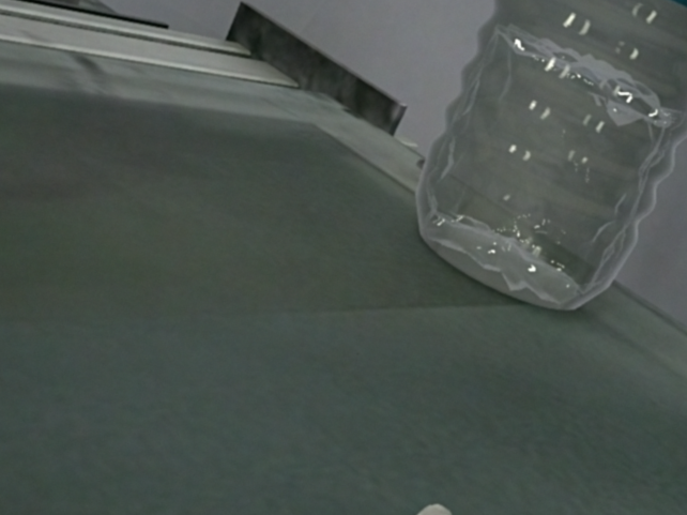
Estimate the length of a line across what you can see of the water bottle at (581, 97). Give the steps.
True span ~ 5.9 cm
Edges: (476, 45), (676, 145)
Span in pixels = sqrt((676 - 476)**2 + (145 - 45)**2) = 224 px
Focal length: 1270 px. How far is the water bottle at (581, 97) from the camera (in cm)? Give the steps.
Distance from the camera = focal length * true span / span in pixels = 1270 * 5.9 / 224 = 33.5 cm
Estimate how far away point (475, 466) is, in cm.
24.3
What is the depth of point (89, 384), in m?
0.21
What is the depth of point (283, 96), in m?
0.44
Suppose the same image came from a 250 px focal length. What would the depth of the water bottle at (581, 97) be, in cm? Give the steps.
Distance from the camera = focal length * true span / span in pixels = 250 * 5.9 / 224 = 6.6 cm
